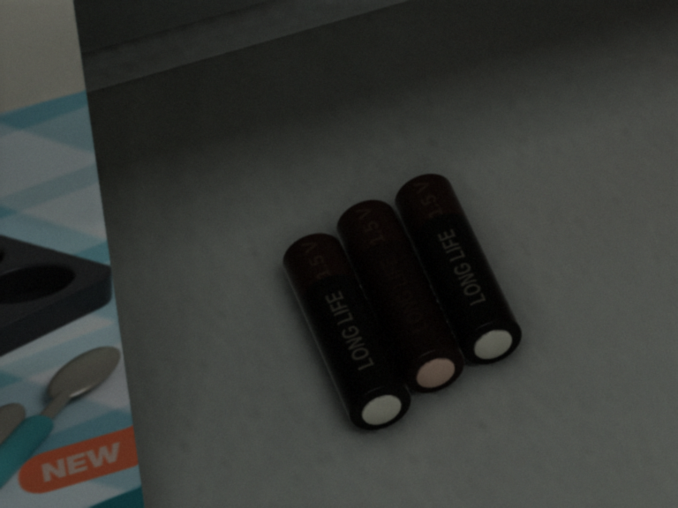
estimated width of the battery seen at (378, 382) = 14 millimetres
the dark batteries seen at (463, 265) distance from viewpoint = 550 millimetres
